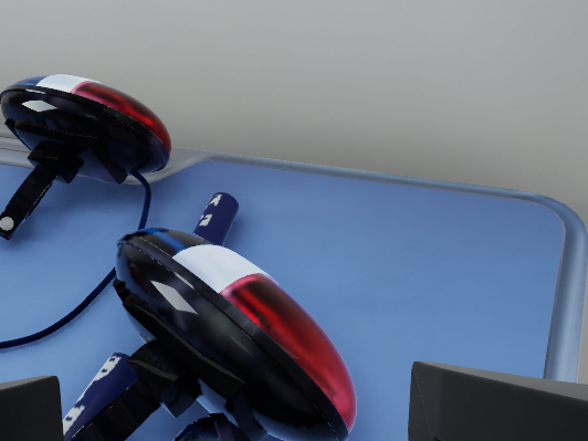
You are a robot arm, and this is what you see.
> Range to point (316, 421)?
171 mm
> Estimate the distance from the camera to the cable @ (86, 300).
261 mm
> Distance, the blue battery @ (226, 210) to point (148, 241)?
74 mm
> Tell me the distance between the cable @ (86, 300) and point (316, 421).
130 mm
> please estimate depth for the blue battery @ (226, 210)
281 mm
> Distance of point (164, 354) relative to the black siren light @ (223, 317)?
27 mm
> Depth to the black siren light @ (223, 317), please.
179 mm
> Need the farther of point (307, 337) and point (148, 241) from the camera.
Point (148, 241)
